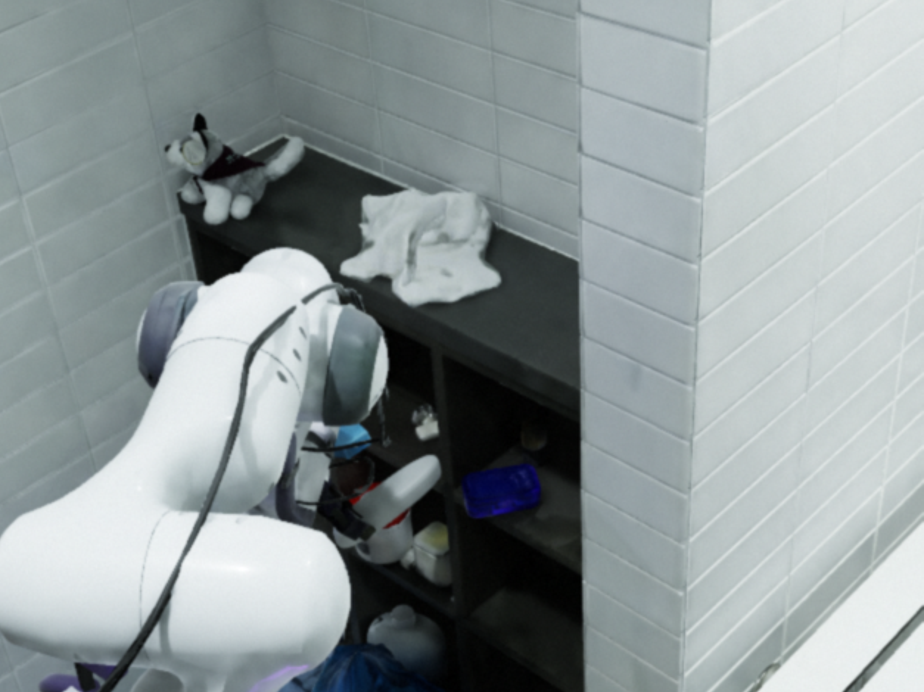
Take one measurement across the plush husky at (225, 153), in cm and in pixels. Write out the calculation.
Physical size: about 13.8 cm
Endpoints: (191, 121), (263, 189)
Apparent size = sqrt((263 - 191)^2 + (189 - 121)^2) = 99 px
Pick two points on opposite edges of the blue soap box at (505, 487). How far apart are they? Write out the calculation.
Physical size: about 10.4 cm
Endpoints: (462, 495), (539, 481)
Apparent size = sqrt((539 - 462)^2 + (495 - 481)^2) = 78 px
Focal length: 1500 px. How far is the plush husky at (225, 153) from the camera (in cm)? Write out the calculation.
Distance from the camera = focal length * physical size / apparent size = 1500 * 13.8 / 99 = 209.1 cm
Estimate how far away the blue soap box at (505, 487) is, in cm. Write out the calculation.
Distance from the camera = focal length * physical size / apparent size = 1500 * 10.4 / 78 = 200.0 cm
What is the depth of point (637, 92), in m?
1.399
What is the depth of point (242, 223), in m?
2.120
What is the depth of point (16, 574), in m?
1.015
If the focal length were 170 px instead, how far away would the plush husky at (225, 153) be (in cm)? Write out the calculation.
Distance from the camera = focal length * physical size / apparent size = 170 * 13.8 / 99 = 23.7 cm
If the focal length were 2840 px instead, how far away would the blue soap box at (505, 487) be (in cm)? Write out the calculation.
Distance from the camera = focal length * physical size / apparent size = 2840 * 10.4 / 78 = 378.7 cm
